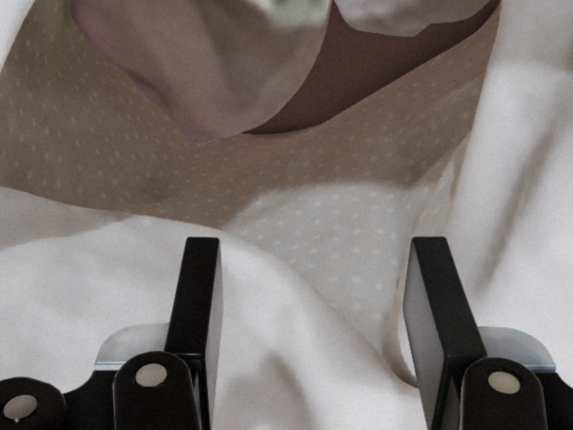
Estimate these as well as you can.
What's the depth of the surface at (133, 230) in this frame in mm? Write numbers in words. three hundred twenty-two millimetres
depth of the surface at (490, 358)
Report lengths in mm. Write numbers in words. one hundred six millimetres
Where along the depth axis is the surface at (311, 253), counting from the camera in mm? Write numbers in words. four hundred nine millimetres
What's the depth of the surface at (291, 67) in this frame in mm? Write numbers in words. four hundred six millimetres
For this image, determine the depth of the surface at (311, 92). Report lengths in mm. Write numbers in words. five hundred seventy-five millimetres
